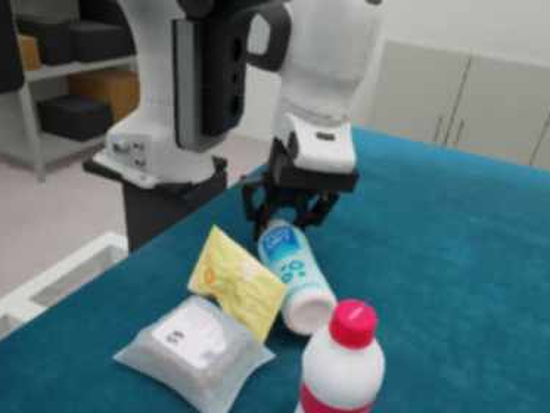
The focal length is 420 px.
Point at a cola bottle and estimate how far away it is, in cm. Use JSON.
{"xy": [344, 394], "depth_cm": 29.5}
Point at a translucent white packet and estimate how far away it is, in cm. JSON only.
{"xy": [201, 375], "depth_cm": 37.4}
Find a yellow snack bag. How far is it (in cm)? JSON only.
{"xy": [239, 295], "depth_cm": 42.9}
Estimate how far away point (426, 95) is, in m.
2.03
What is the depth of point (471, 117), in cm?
199.8
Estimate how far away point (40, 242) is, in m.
1.73
